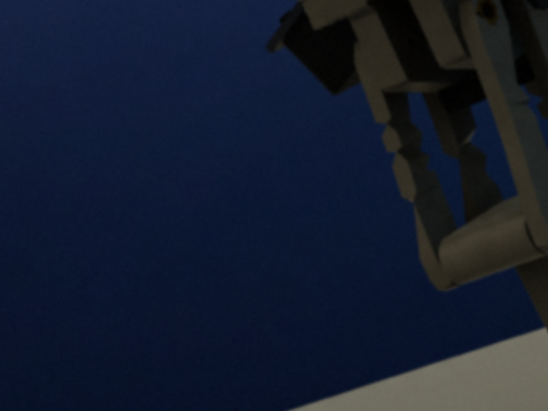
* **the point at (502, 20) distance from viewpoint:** 60.7 centimetres
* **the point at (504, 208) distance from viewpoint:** 62.2 centimetres
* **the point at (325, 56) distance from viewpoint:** 65.6 centimetres
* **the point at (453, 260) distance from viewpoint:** 61.3 centimetres
